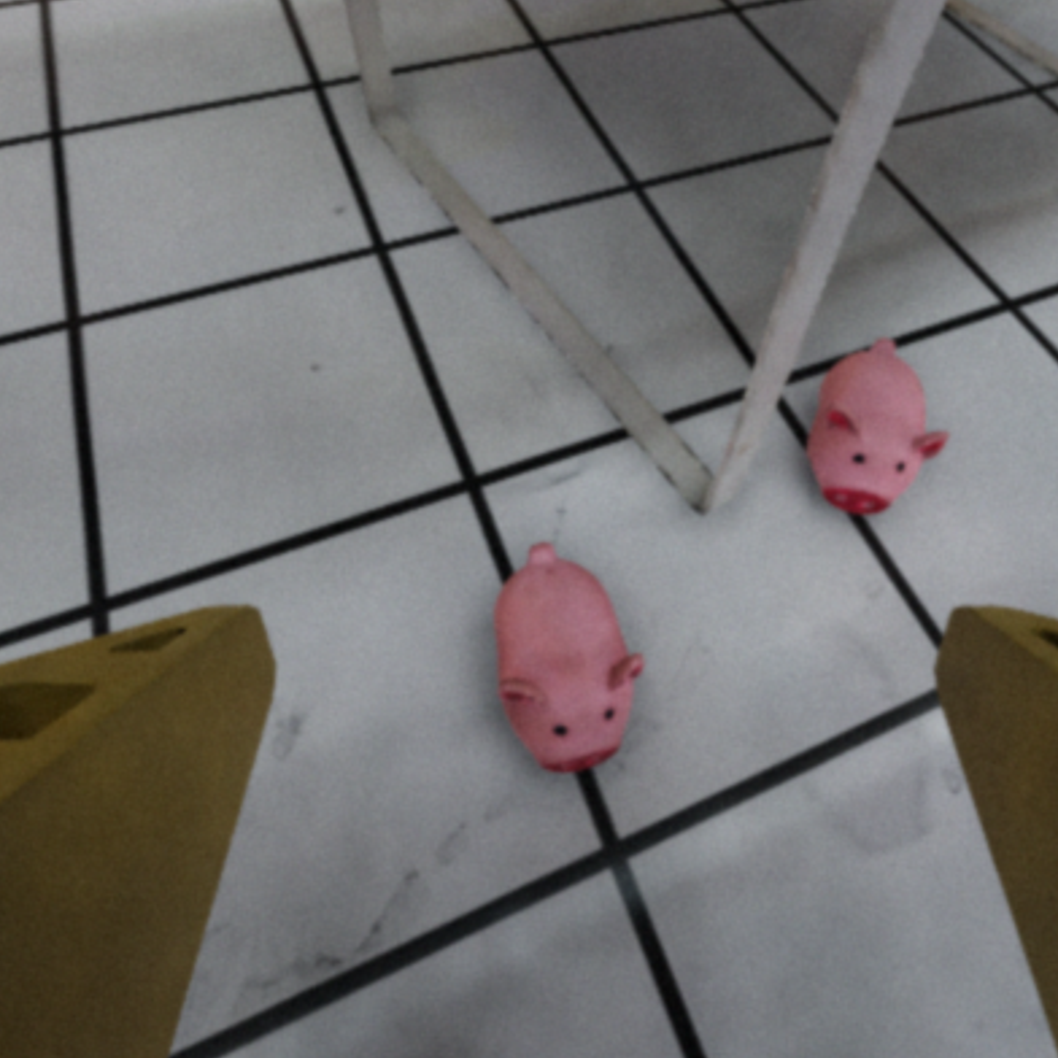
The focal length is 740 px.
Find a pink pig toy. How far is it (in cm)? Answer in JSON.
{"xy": [549, 697], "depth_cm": 15.9}
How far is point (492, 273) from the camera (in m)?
0.257
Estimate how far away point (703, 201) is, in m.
0.283
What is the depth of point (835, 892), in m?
0.164
